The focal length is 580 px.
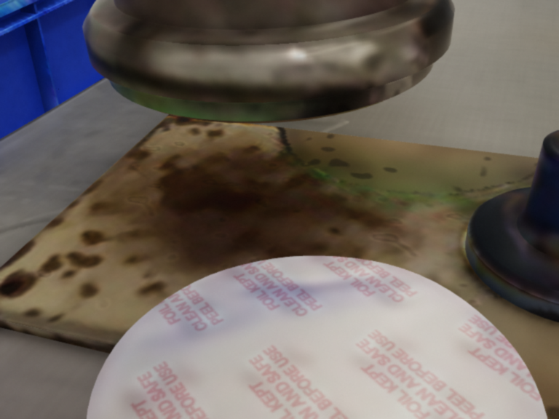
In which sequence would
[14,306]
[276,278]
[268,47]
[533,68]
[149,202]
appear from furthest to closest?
1. [533,68]
2. [149,202]
3. [14,306]
4. [268,47]
5. [276,278]

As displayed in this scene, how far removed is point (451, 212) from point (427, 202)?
0.012 m

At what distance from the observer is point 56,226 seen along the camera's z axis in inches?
10.50

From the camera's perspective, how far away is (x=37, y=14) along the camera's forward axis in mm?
490

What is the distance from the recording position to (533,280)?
0.205m

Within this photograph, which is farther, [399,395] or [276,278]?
[276,278]

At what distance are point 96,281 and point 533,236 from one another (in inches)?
6.66

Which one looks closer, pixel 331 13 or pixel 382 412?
pixel 382 412

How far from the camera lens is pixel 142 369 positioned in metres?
0.085

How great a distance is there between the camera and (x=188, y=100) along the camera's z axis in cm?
17.4

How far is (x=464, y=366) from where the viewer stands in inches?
3.27

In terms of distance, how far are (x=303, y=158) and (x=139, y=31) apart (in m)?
0.151

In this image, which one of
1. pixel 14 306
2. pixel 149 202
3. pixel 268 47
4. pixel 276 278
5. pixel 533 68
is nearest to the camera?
pixel 276 278

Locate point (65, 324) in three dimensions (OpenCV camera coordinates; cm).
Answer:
(-7.8, 4.2, 21.3)

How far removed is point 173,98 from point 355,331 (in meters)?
0.110

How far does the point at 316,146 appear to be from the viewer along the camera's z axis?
322 mm

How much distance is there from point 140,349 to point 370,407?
35 millimetres

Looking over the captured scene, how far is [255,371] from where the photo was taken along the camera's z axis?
0.275ft

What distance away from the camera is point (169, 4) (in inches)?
6.61

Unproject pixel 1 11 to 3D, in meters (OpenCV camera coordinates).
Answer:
(-0.214, -0.153, 0.449)

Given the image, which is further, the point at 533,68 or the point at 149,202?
the point at 533,68

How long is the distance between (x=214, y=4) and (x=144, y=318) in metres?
0.101

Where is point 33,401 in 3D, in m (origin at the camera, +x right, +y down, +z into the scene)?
(-0.080, 0.063, 0.190)
